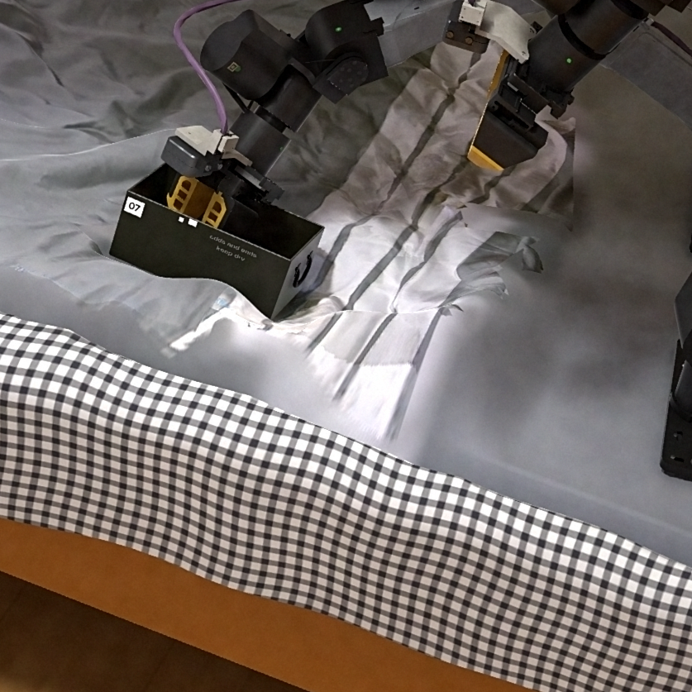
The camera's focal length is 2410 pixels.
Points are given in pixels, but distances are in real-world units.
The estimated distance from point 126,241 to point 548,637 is 0.6 m.
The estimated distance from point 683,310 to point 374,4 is 0.4 m.
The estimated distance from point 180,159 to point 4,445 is 0.3 m.
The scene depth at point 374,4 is 2.4 m.
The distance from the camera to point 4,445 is 2.3 m.
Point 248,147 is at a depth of 2.4 m.
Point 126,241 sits 2.4 m from the camera.
